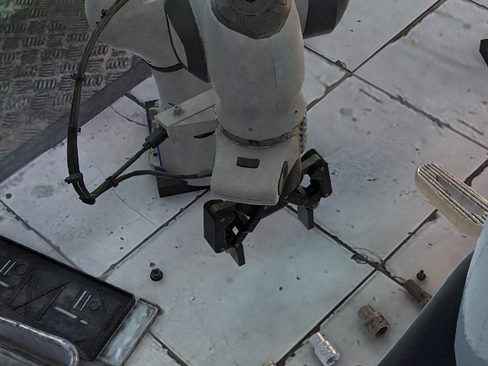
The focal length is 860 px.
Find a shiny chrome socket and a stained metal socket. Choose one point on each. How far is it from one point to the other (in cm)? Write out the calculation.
Shiny chrome socket: pixel (319, 345), depth: about 117.2 cm
Stained metal socket: pixel (366, 313), depth: about 119.8 cm
Difference in the image plane: about 7.8 cm
Depth difference = 119.8 - 117.2 = 2.6 cm
Total distance = sqrt(difference in the image plane^2 + depth difference^2) = sqrt(7.8^2 + 2.6^2) = 8.2 cm
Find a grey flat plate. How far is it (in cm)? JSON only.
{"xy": [126, 338], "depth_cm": 122.9}
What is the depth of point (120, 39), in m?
1.125
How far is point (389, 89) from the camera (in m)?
1.519
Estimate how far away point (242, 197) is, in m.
0.799
